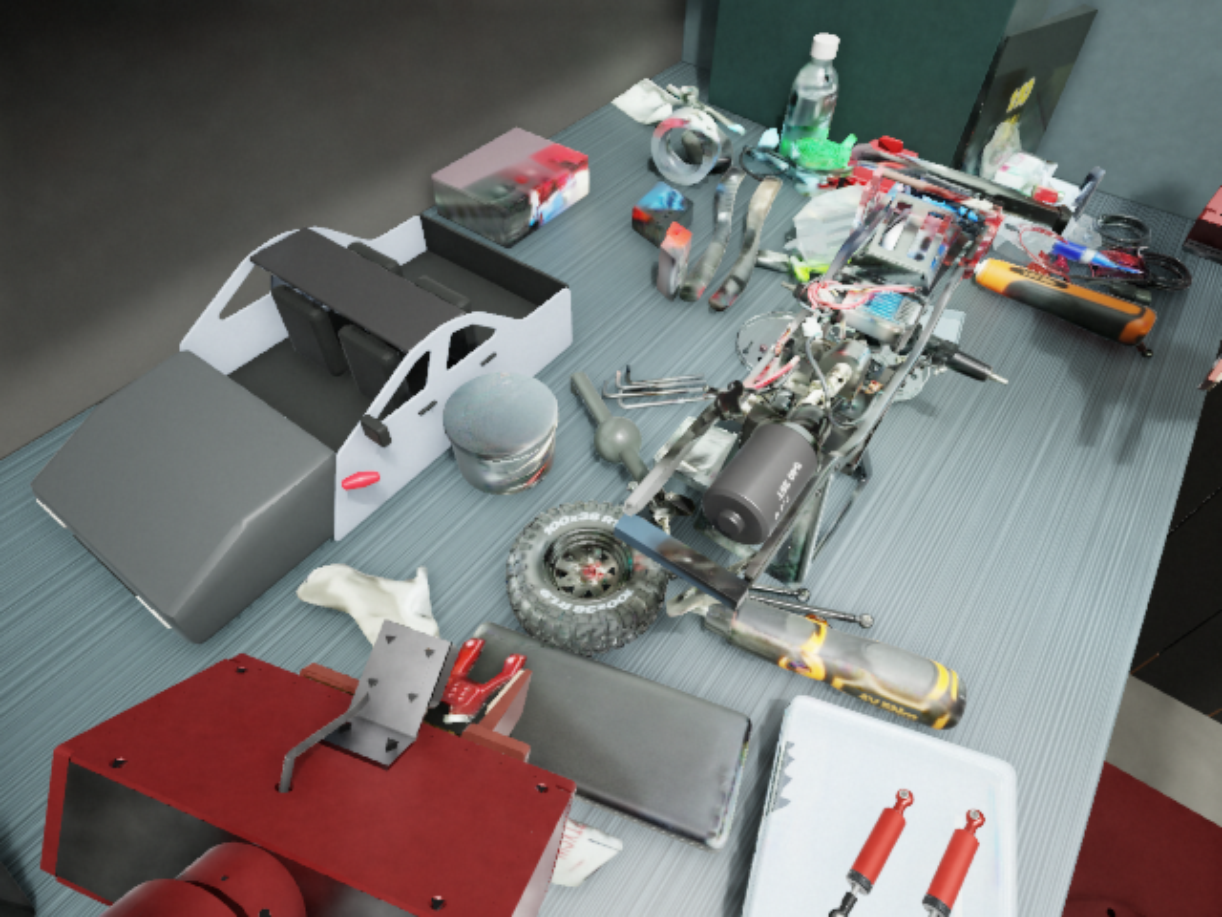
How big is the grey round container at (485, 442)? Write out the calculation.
Physical size ≈ 8.8 cm
Opposite edges: (500, 373), (500, 494)
Size in pixels = 494 - 373 = 121 px
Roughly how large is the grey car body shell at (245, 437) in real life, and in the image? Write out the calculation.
Physical size ≈ 36.9 cm
Opposite edges: (99, 562), (479, 240)
Size in pixels = sqrt((479 - 99)^2 + (562 - 240)^2) = 498 px
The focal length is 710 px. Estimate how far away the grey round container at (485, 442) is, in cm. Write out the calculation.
Depth = focal length * physical size / size in pixels = 710 * 8.8 / 121 = 51.6 cm
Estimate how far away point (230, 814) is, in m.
0.198
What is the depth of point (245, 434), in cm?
44.9
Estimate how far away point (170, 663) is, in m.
0.424
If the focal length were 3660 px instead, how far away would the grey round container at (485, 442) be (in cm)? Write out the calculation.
Depth = focal length * physical size / size in pixels = 3660 * 8.8 / 121 = 266.2 cm
